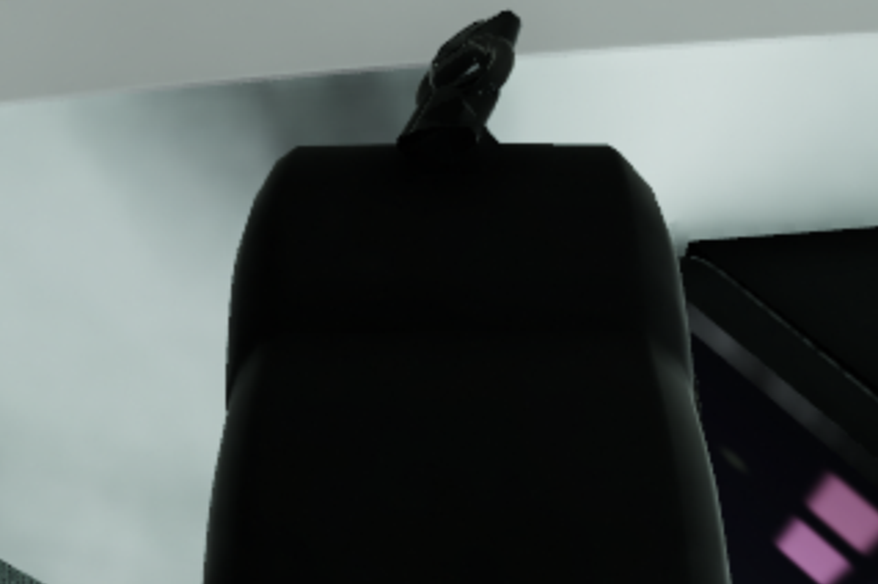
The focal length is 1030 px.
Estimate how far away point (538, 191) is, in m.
0.09
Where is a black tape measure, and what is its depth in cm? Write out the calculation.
Pixel: (405, 417)
Edge pixels: (212, 484), (715, 484)
Apparent span = 715 − 212 = 503 px
Real span ≈ 3.8 cm
Distance = focal length × real span ÷ apparent span = 1030 × 3.8 ÷ 503 = 7.8 cm
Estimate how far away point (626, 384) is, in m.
0.08
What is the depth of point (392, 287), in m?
0.08
